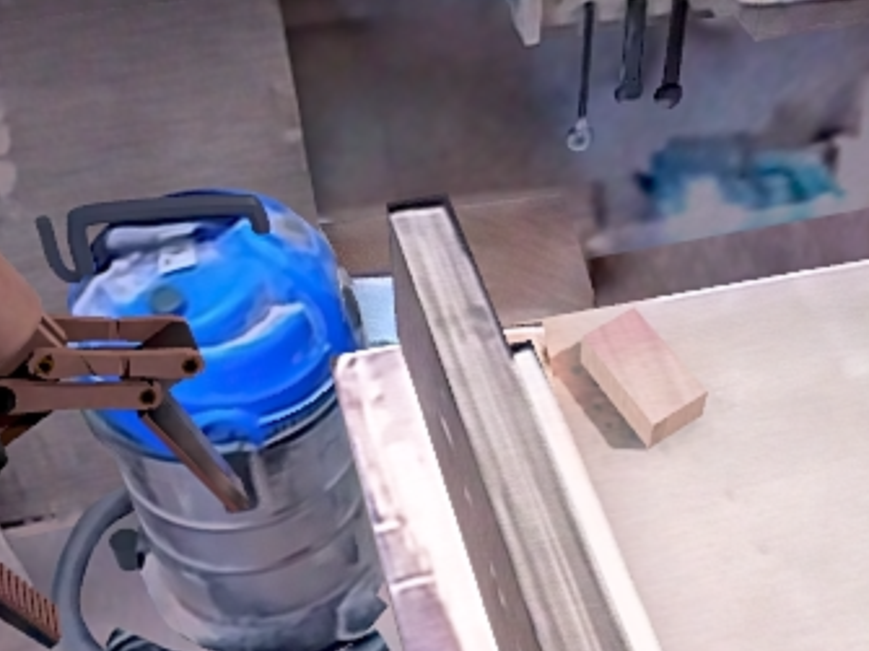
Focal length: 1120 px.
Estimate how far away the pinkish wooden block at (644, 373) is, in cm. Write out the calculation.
Actual size: about 4.9 cm
Opposite edges: (612, 399), (671, 352)
Size in pixels = sqrt((671 - 612)^2 + (399 - 352)^2) = 75 px
Distance = focal length * actual size / size in pixels = 1120 * 4.9 / 75 = 73.2 cm
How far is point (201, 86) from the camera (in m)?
1.535
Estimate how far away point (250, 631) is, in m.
1.560
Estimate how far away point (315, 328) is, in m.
1.271
